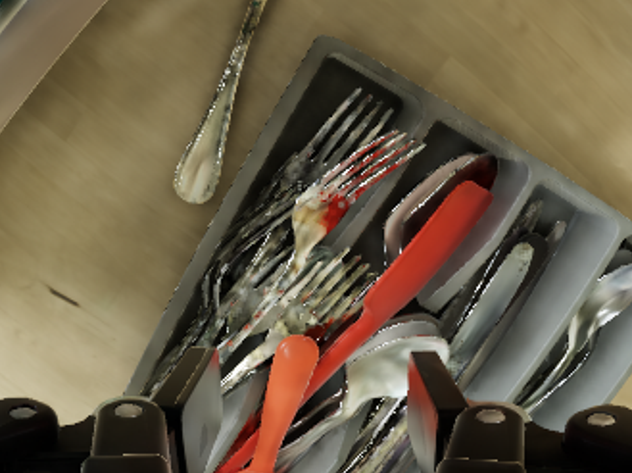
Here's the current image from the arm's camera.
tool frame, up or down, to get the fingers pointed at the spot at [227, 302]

Down

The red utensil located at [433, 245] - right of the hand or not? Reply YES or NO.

YES

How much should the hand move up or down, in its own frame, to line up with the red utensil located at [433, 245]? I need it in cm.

Up 1.4 centimeters

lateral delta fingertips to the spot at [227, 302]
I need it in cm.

Left 4.9 centimeters

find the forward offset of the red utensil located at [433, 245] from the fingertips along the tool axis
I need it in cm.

About 12.8 centimeters

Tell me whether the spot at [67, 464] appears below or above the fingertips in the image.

Below

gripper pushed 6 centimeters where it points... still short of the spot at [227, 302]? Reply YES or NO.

YES

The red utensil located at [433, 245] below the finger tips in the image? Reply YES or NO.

NO

